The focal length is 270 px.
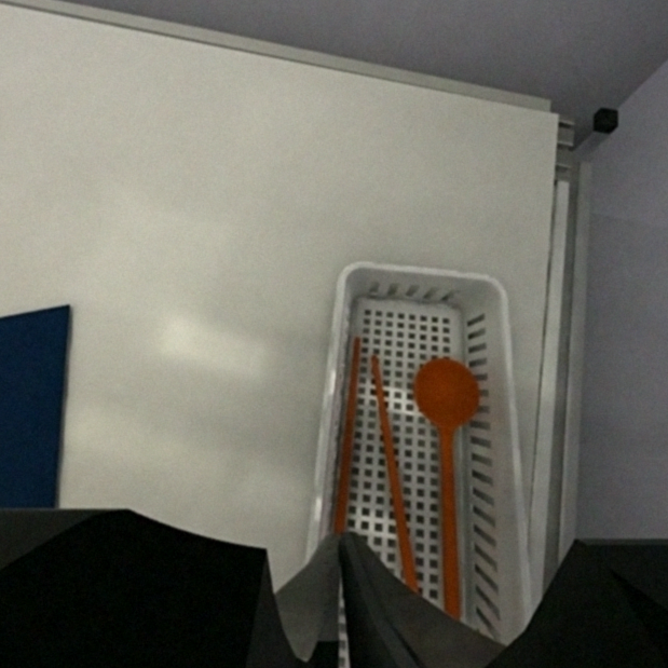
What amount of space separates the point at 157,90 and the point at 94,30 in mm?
134

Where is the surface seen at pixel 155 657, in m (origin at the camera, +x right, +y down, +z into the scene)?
(-0.013, 0.024, 0.022)

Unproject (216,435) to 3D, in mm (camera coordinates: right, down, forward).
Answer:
(-85, 68, 197)

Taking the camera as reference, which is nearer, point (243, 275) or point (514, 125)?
point (243, 275)

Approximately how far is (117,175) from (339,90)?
0.24m

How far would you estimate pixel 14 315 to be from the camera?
0.679 ft

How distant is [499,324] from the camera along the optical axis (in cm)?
17.4

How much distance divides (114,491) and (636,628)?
10.11 inches

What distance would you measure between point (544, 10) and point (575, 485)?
40.4 cm

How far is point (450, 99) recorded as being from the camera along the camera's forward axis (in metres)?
0.26

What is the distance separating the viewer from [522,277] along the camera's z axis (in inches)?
8.89

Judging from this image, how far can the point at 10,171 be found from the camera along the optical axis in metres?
0.24

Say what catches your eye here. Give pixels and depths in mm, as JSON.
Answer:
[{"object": "small white basket", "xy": [357, 296], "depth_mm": 214}, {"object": "orange chopstick", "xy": [394, 484], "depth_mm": 182}, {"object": "orange spoon", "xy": [454, 384], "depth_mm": 196}]

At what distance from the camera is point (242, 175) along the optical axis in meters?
0.24

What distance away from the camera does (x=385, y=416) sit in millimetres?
189

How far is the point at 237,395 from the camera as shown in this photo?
0.20 metres

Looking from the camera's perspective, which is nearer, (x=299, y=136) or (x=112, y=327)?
(x=112, y=327)

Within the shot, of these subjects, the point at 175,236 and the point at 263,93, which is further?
the point at 263,93
